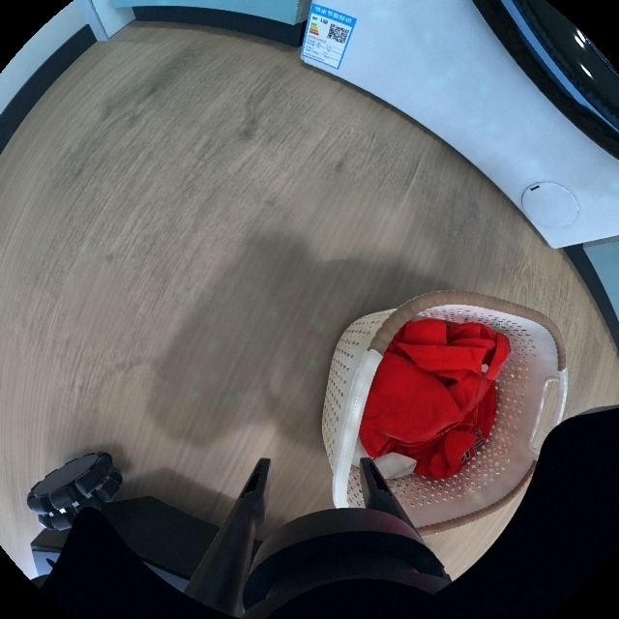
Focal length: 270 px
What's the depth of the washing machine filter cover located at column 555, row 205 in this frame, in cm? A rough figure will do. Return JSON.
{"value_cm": 29}
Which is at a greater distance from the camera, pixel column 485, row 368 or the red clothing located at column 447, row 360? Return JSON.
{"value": "pixel column 485, row 368"}
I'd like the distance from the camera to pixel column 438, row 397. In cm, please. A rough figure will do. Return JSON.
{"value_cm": 25}
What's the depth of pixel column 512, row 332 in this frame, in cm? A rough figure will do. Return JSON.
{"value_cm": 27}
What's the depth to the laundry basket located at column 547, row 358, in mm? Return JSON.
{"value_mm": 234}
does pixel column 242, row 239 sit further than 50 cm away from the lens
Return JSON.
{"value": false}
